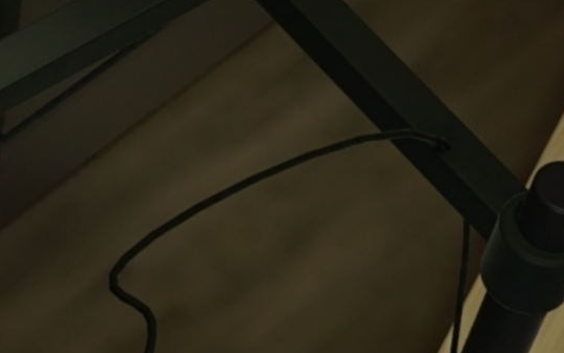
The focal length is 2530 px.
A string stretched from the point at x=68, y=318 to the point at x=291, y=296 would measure 0.22 meters.
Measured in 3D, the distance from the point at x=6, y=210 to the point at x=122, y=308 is 0.15 meters.
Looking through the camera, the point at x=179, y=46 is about 2.48 meters away.
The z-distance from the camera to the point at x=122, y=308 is 2.43 meters.
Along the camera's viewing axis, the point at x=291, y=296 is 2.47 meters out.
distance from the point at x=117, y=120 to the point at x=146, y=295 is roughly 0.18 meters
